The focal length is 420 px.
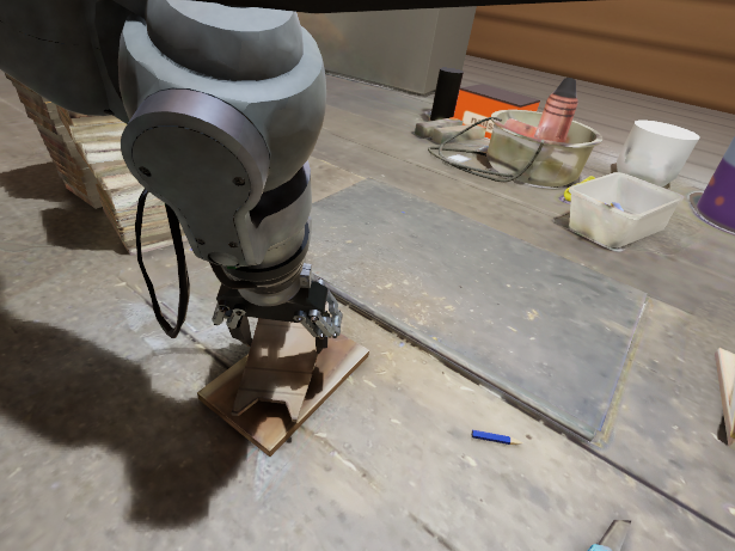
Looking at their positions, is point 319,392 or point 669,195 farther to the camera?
point 669,195

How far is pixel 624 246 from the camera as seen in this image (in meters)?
0.801

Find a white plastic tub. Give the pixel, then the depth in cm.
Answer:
(605, 228), 78.1 cm

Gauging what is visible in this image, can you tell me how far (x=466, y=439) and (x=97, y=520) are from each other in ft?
1.095

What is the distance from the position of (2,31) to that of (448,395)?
458mm

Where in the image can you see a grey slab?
(479, 302)

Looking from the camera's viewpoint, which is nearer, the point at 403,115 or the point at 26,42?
the point at 26,42

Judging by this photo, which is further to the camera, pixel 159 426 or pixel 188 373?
pixel 188 373

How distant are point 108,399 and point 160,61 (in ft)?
1.246

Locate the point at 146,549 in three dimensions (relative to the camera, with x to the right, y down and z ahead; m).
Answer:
(-0.171, 0.212, 0.325)

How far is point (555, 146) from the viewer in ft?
3.039

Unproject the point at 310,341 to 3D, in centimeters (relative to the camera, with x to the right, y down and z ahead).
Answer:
(-6.3, 7.3, 46.5)

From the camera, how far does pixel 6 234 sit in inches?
24.53

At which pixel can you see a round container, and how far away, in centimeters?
[570,159], 94.9 centimeters

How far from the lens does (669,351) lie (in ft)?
1.884

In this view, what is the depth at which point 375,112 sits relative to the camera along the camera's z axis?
1.343 metres

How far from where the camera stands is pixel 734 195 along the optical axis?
877mm

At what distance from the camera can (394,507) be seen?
1.215ft

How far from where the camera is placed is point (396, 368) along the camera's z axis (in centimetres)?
49.8

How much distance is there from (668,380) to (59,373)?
27.97 inches
